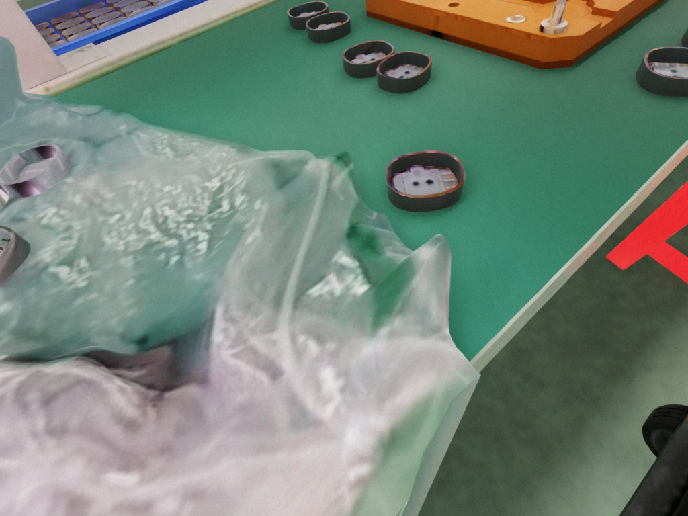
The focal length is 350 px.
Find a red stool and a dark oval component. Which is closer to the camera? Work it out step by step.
Red stool: pixel (650, 232), depth ≈ 80.7 cm
Dark oval component: pixel (435, 191), depth ≈ 13.2 cm
Comparison: 13.2 < 80.7
Answer: dark oval component
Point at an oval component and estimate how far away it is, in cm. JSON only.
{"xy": [38, 178], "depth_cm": 15.7}
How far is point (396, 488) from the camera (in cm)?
6.0
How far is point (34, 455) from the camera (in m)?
0.073
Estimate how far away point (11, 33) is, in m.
0.207
